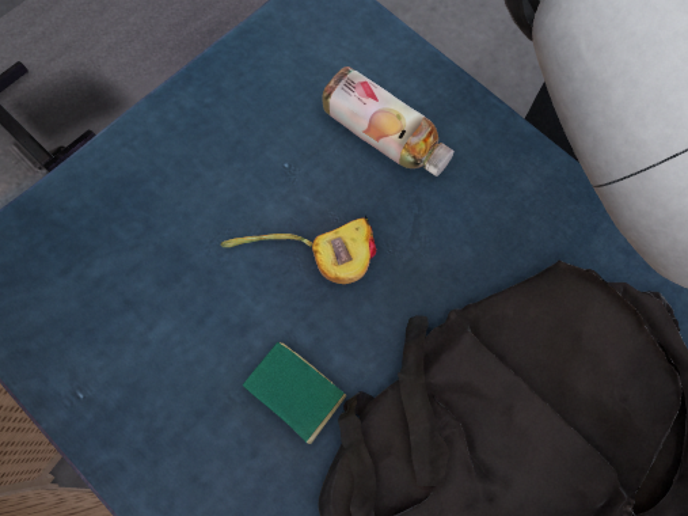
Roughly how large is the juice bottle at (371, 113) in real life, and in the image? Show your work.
Real size ≈ 16.1 cm
Endpoints: (327, 84), (432, 154)
Size in pixels = √((432 − 327)² + (154 − 84)²) = 126 px
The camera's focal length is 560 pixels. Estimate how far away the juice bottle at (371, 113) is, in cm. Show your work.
Distance from the camera = focal length × real size ÷ size in pixels = 560 × 16.1 ÷ 126 = 71.6 cm
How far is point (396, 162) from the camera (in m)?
0.73
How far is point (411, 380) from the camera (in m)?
0.63
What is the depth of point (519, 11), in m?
0.38
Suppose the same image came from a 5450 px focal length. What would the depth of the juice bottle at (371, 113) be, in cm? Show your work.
Distance from the camera = focal length × real size ÷ size in pixels = 5450 × 16.1 ÷ 126 = 696.4 cm
